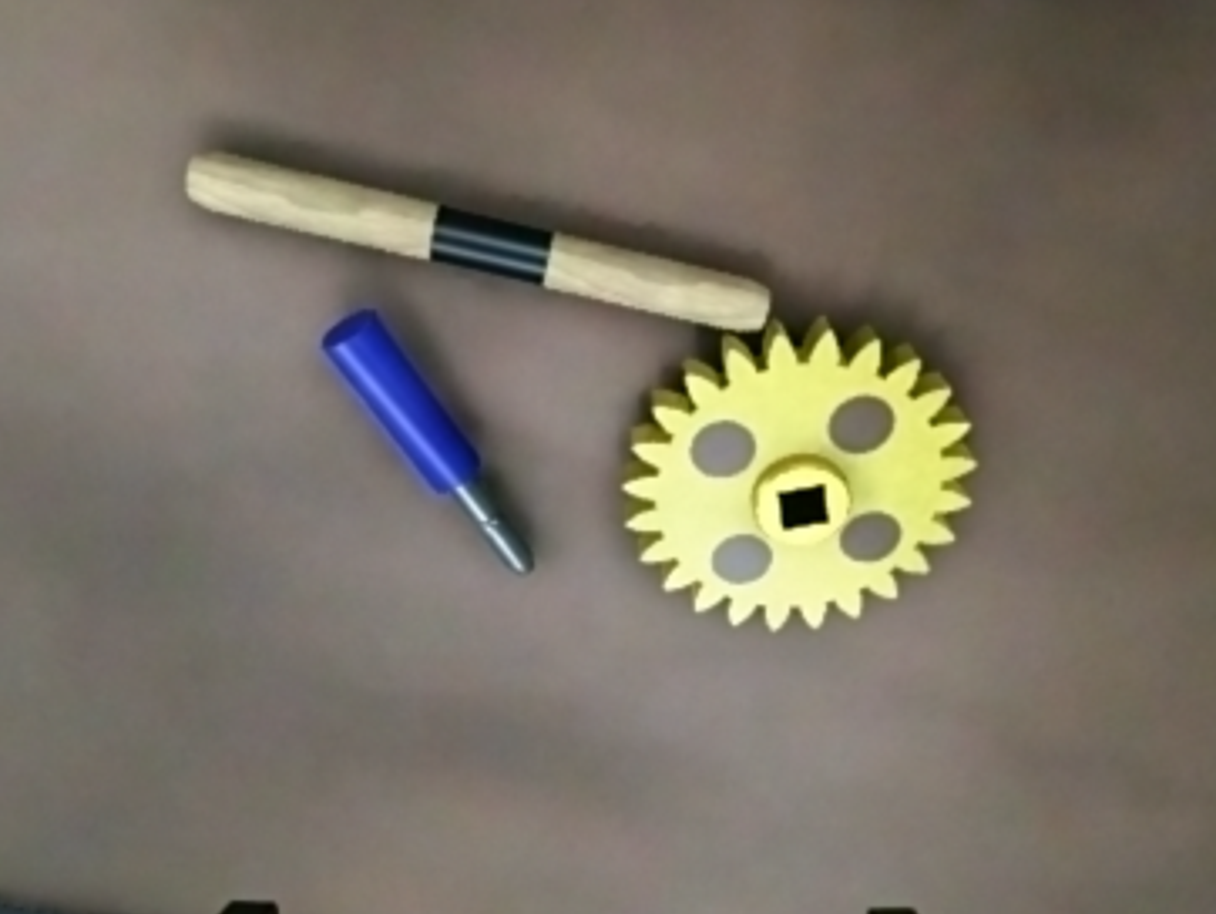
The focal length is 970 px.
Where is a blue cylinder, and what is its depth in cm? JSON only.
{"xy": [408, 408], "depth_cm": 19.4}
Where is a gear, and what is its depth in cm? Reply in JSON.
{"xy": [750, 502], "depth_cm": 21.0}
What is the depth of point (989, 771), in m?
0.277
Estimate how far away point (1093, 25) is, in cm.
17.5
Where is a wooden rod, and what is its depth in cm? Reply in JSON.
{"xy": [602, 263], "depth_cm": 18.4}
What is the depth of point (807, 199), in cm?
18.9
